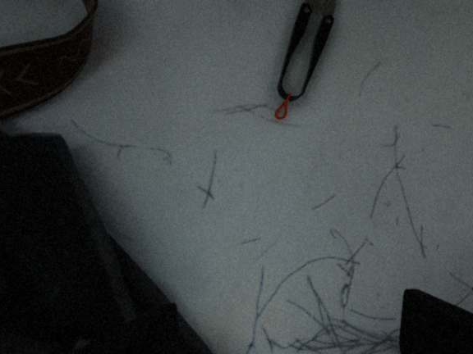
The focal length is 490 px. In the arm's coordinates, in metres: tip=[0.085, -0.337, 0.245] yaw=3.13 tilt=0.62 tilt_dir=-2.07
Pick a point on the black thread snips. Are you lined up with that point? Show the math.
Black thread snips: at (297, 32)
Spot straight below the gripper: (176, 293)
Error right in the picture: about 0.077 m
Error up in the picture: about 0.179 m
Picture right, in the arm's axes = (cos(yaw), sin(yaw)) = (cos(3.13), sin(3.13)) = (-1.000, 0.012)
Picture up, in the arm's axes = (-sin(yaw), cos(yaw)) = (-0.012, -1.000)
Move = error right * picture right + error up * picture up = 0.077 * (-1.000, 0.012) + 0.179 * (-0.012, -1.000) = (-0.079, -0.178) m
Goal = tip + move = (0.085, -0.337) + (-0.079, -0.178) = (0.006, -0.515) m
Distance to move = sqrt((-0.079)^2 + (-0.178)^2) = 0.195 m
Lined up (within 0.02 m)? 0.195 >= 0.02, so no
